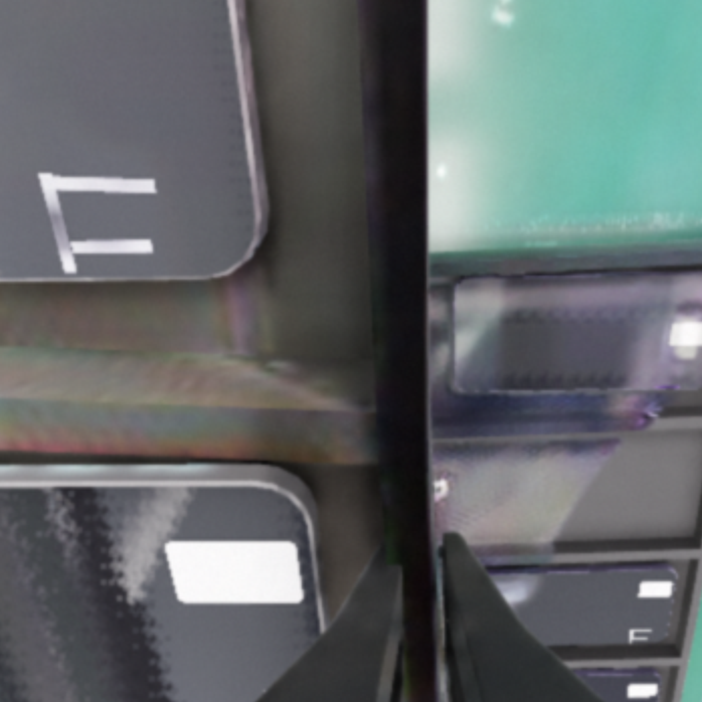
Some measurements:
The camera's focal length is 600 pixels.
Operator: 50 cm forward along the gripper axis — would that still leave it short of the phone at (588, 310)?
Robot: no
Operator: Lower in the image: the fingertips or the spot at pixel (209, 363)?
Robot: the fingertips
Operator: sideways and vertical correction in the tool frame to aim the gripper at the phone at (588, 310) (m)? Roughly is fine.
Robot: right 0.10 m / down 0.04 m
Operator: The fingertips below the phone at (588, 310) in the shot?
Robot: yes
